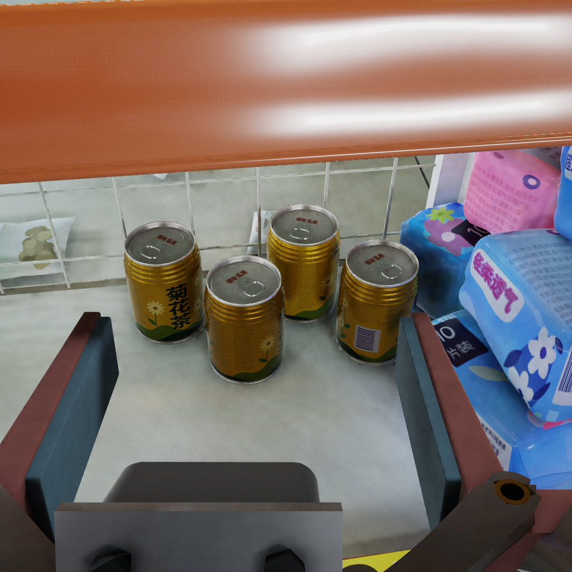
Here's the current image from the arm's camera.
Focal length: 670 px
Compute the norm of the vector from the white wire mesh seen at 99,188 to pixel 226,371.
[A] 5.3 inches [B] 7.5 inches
B
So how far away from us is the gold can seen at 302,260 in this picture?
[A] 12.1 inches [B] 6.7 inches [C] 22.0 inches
C
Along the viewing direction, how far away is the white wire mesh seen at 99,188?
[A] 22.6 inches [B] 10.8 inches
A
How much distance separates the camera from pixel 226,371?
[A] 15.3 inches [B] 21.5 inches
B
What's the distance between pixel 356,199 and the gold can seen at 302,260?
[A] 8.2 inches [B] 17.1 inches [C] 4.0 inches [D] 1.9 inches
A
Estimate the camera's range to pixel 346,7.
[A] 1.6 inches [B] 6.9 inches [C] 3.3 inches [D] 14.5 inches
B
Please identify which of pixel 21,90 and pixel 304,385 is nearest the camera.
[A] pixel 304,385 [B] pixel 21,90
B
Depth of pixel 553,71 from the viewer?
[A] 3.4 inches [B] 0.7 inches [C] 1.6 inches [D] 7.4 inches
D
